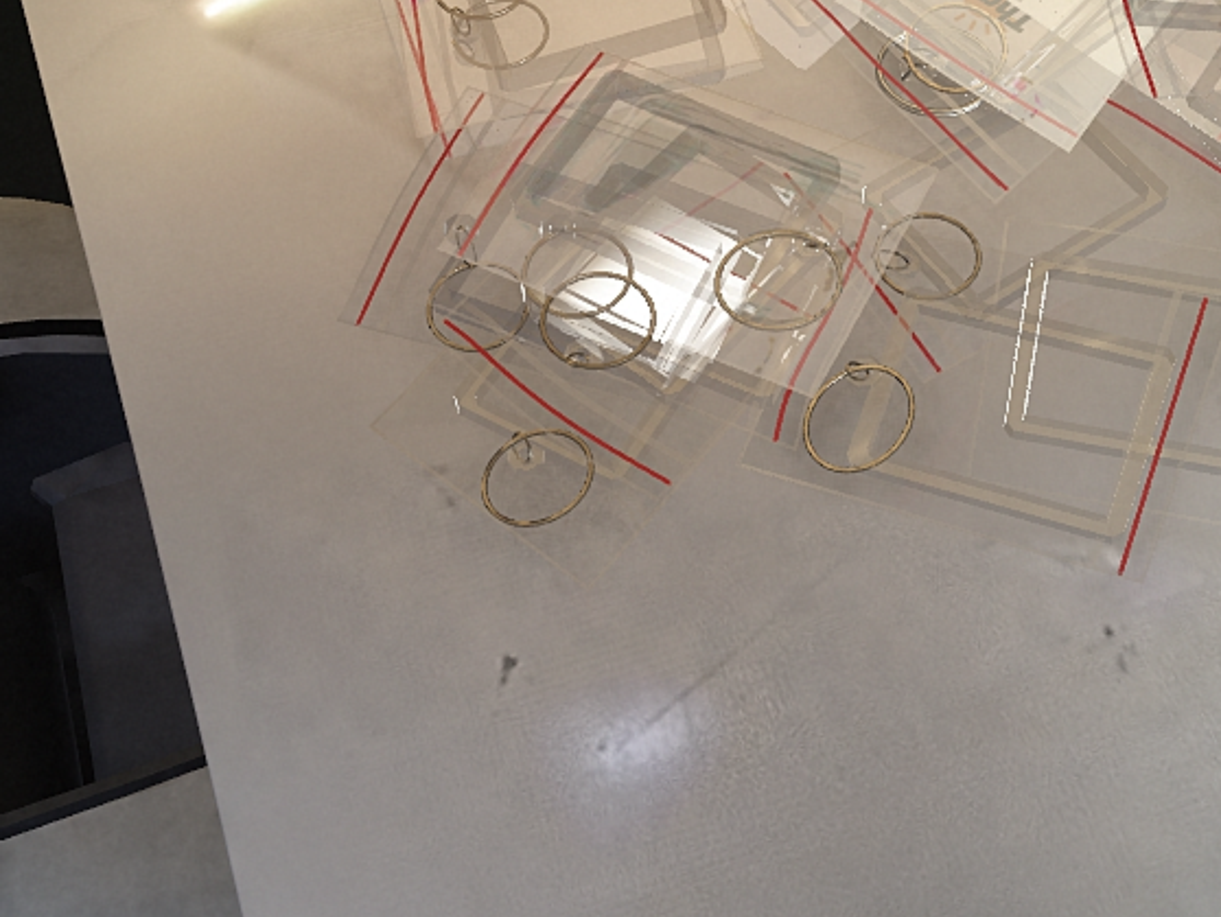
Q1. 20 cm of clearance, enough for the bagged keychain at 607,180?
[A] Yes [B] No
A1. A

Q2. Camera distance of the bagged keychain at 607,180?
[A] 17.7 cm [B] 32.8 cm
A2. B

